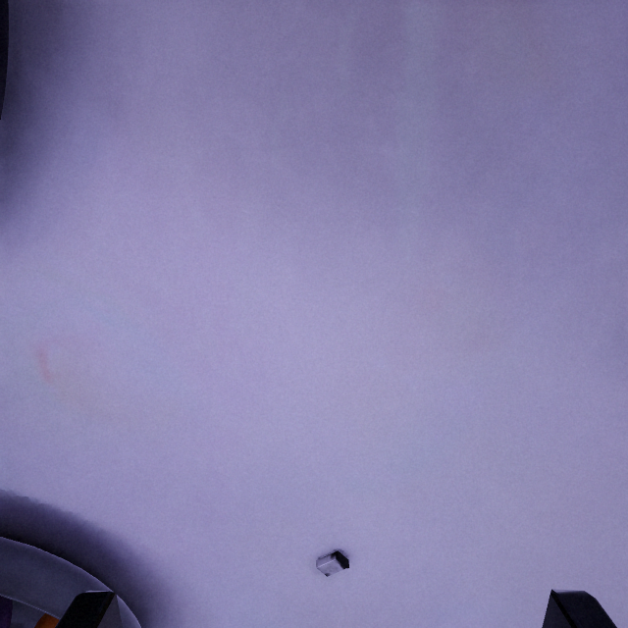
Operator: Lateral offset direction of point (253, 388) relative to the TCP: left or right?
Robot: left
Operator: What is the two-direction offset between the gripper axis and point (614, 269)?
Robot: 12.4 cm to the right and 5.6 cm up should do it.
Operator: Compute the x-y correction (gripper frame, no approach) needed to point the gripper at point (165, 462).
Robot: To center point (165, 462) on the tool axis, the gripper moves 8.7 cm to the left and 5.5 cm down.
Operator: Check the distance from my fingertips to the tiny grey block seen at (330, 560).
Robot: It measures 17.6 cm.
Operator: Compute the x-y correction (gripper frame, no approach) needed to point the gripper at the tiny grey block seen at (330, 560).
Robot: Aligning the claw with the tiny grey block seen at (330, 560) in the gripper frame takes 0.7 cm to the right and 13.5 cm down.
